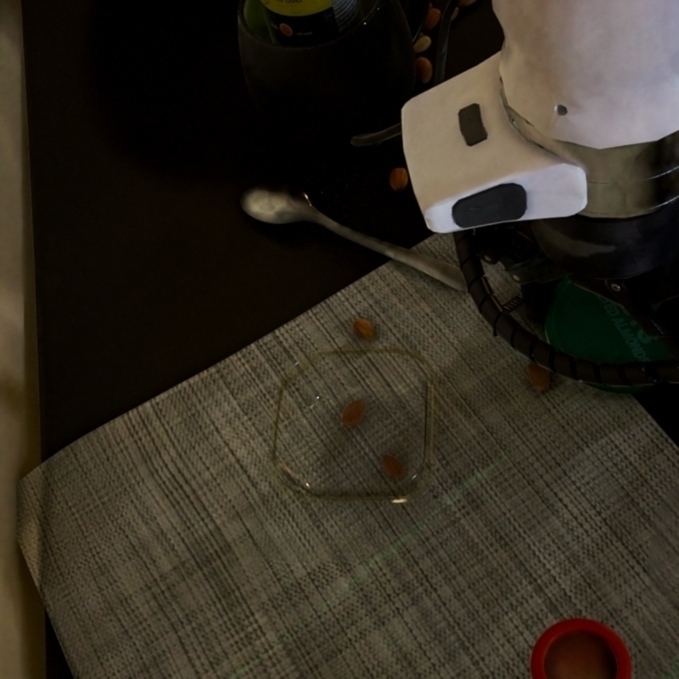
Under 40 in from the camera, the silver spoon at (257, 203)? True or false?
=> True
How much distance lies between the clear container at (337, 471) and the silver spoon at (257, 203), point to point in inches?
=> 7.6 in
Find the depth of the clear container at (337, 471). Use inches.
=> 25.3 in
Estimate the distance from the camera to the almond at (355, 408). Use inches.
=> 25.7 in
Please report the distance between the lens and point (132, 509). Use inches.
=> 25.8 in
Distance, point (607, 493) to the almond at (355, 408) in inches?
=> 5.6 in
